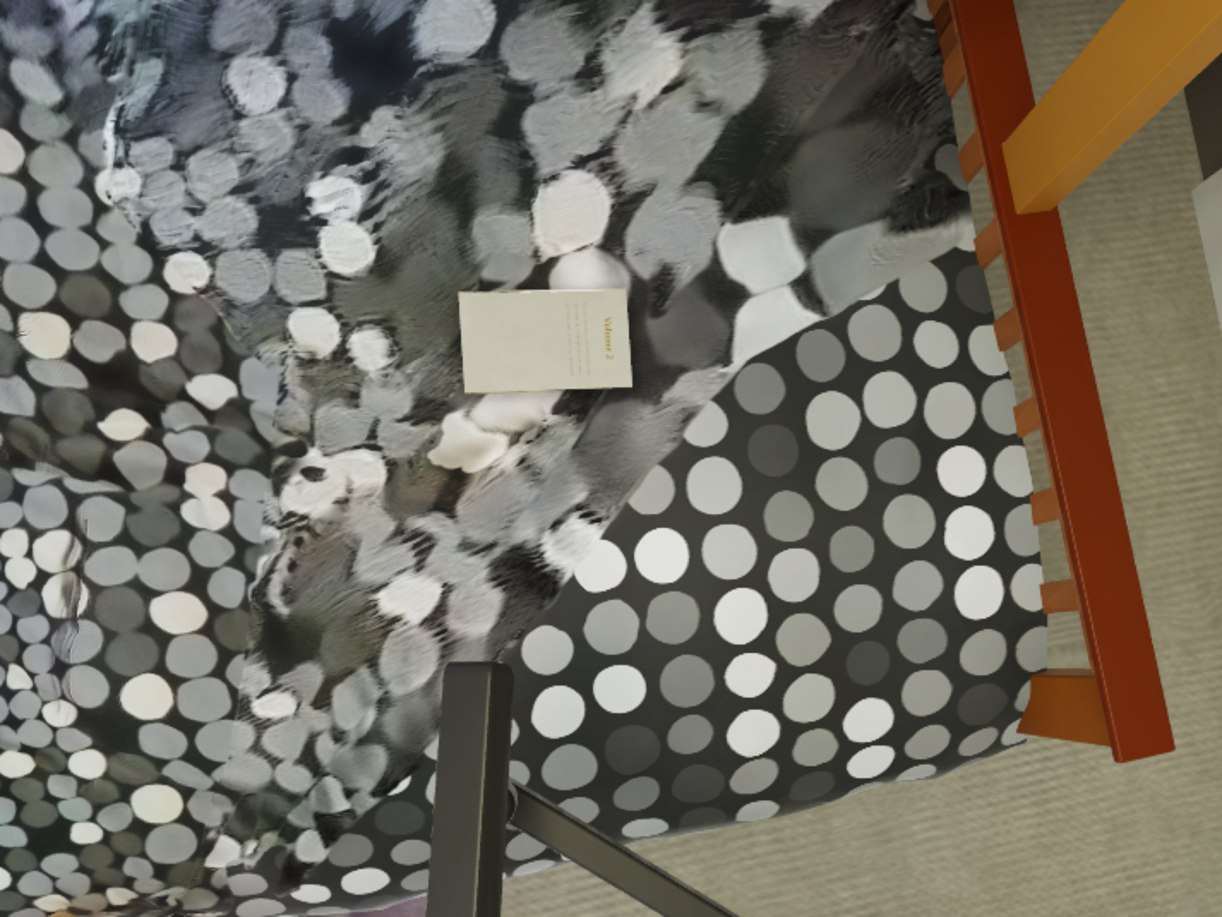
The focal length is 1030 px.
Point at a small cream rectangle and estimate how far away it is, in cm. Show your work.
Location: (568, 348)
Edge pixels: (461, 343), (628, 338)
Apparent size = sqrt((628 - 461)^2 + (343 - 338)^2) = 167 px
True size ≈ 17.3 cm
Depth = focal length * true size / apparent size = 1030 * 17.3 / 167 = 106.7 cm
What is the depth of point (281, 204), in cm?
105.3
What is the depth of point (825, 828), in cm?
184.2
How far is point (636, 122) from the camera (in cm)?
111.3
